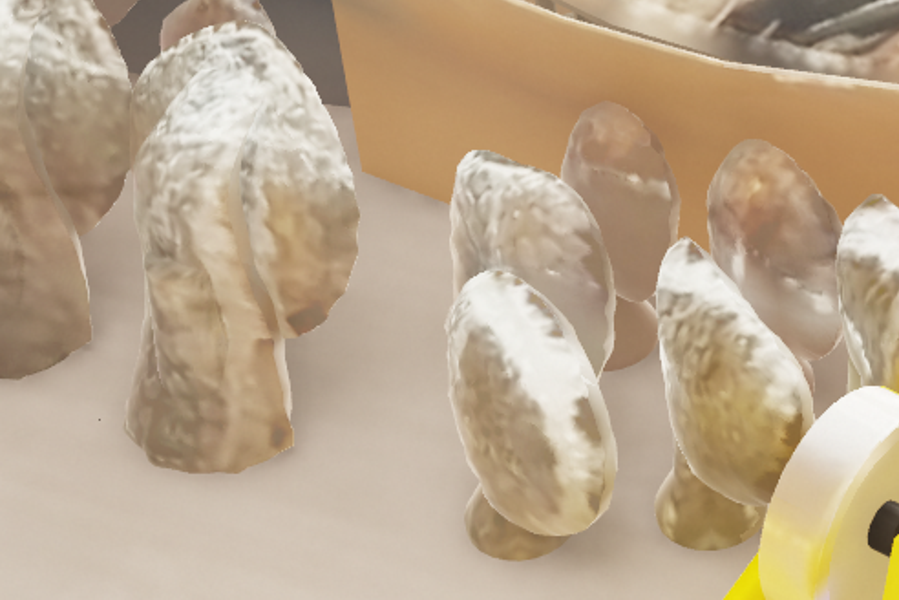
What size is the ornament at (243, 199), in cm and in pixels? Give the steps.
True size ~ 17.4 cm
Opposite edges: (237, 473), (248, 22)
Size in pixels = sqrt((248 - 237)**2 + (473 - 22)**2) = 451 px
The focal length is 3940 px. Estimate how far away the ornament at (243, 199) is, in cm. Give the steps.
Distance = focal length * true size / size in pixels = 3940 * 17.4 / 451 = 152.0 cm
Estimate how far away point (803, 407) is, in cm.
138.2
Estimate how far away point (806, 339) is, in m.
1.447
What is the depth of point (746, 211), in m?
1.445
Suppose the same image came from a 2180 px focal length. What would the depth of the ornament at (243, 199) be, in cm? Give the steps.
Distance = focal length * true size / size in pixels = 2180 * 17.4 / 451 = 84.1 cm
